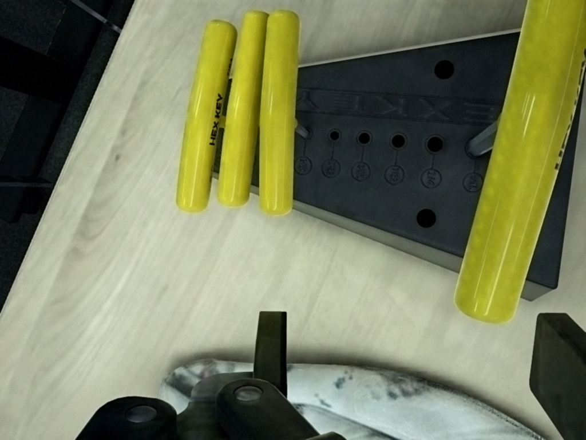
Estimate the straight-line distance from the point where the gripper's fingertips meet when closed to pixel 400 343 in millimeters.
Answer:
212

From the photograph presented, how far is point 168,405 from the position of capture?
0.373 ft

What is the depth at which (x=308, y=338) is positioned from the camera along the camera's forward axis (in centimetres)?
38.1

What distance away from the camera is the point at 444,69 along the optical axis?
0.352 metres

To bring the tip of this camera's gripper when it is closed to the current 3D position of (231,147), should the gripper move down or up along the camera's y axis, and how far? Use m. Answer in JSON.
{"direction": "up", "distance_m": 0.060}

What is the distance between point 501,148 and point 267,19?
11.9 centimetres

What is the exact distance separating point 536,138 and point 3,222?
4.325 feet

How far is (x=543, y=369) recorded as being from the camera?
6.21 inches

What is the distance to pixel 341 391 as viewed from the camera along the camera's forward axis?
36.4 cm

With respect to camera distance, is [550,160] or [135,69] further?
[135,69]

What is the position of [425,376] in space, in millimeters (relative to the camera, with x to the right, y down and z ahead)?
(76, 90, 375)

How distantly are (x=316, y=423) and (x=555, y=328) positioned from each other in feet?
0.790

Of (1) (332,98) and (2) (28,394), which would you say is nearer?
(1) (332,98)

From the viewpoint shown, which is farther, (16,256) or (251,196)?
(16,256)

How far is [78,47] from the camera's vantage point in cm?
118.8

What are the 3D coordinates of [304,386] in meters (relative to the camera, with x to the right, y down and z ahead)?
(0.007, 0.092, 0.364)

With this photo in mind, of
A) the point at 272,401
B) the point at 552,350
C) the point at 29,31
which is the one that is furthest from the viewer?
the point at 29,31

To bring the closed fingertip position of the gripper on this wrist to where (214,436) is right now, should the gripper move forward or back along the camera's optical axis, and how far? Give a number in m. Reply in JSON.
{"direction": "back", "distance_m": 0.055}

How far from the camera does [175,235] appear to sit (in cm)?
38.7

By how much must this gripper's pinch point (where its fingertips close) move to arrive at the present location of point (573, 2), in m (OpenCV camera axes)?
(0.048, -0.091, 0.010)

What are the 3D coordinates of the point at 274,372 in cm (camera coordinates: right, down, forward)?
(-0.4, 3.0, 13.0)

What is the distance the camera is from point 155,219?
38.8 centimetres

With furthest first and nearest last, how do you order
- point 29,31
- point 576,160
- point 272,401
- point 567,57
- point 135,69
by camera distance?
point 29,31 > point 135,69 > point 576,160 > point 567,57 > point 272,401

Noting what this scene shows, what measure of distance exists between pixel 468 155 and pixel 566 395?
19.9 centimetres

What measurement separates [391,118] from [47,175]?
111.5 centimetres

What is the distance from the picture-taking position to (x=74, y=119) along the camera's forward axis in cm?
130.3

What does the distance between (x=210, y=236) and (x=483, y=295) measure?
22.1 cm
